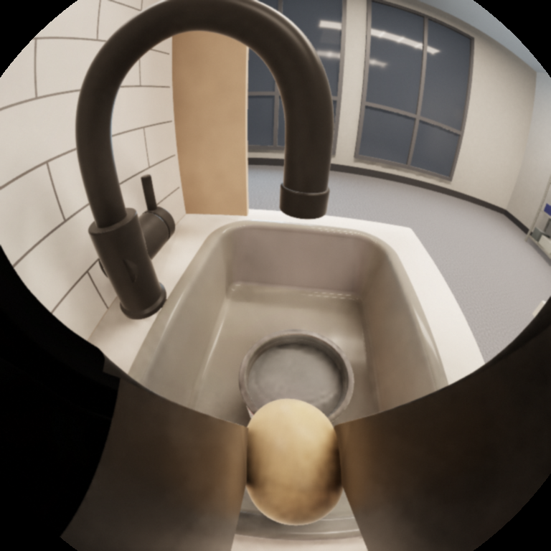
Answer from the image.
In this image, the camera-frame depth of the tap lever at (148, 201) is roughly 5.4 inches.
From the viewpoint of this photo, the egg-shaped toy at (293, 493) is 1.7 inches away.
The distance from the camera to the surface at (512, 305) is 38.4 inches.
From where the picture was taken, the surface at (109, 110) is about 2.7 inches away.
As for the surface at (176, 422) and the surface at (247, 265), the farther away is the surface at (247, 265).
